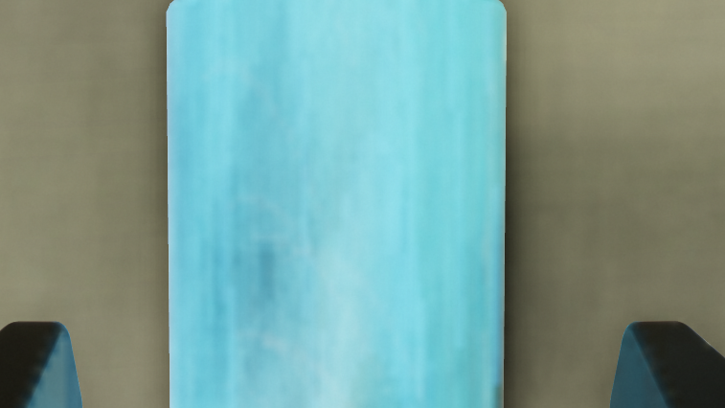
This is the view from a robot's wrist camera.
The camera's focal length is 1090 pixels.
**Question:** Compute the depth of the surface at x=113, y=365 in camera coordinates. (in m)
**Answer:** Somewhere near 0.125 m.

**Question:** How far back from the lens is the large blue cylinder at x=317, y=303, in m?
**Answer:** About 0.092 m from the camera.

**Question:** I need the depth offset of the surface at x=711, y=87 relative to the surface at x=312, y=372, please. (in m)
**Answer:** 0.033 m more distance.

